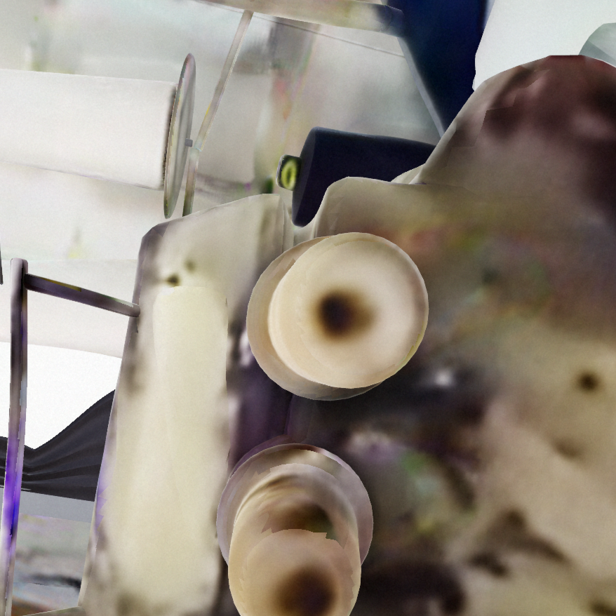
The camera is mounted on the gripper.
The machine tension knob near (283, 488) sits 8.1 centimetres from the camera.
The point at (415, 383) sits 10.3 centimetres from the camera.
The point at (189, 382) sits 11.2 centimetres from the camera.
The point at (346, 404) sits 10.4 centimetres from the camera.
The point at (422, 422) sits 10.4 centimetres from the camera.
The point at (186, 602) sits 11.0 centimetres from the camera.
